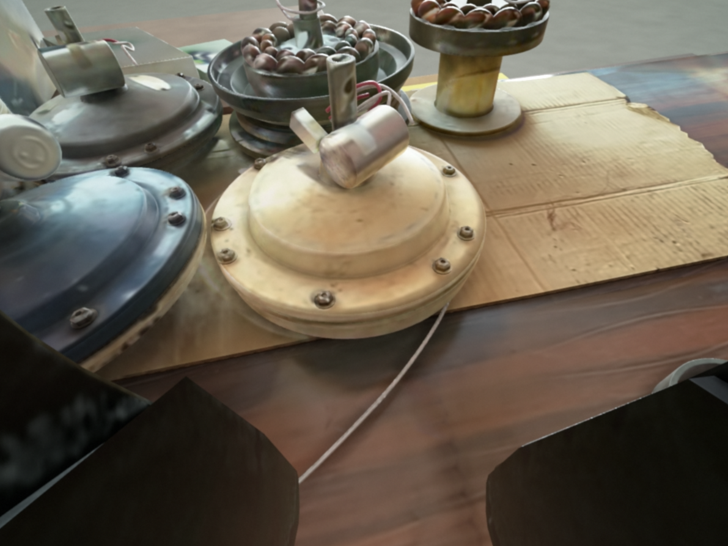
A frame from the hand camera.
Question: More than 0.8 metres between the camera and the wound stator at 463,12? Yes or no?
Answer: No

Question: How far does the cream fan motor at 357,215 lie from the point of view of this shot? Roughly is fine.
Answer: Approximately 0.21 metres

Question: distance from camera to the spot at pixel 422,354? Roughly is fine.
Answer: Approximately 0.23 metres

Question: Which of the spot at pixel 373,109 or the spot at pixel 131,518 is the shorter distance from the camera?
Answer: The spot at pixel 131,518

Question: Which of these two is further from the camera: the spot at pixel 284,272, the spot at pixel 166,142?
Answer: The spot at pixel 166,142

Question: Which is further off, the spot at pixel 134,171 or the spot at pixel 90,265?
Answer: The spot at pixel 134,171

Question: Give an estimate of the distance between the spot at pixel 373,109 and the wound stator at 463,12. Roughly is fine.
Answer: Approximately 0.19 metres

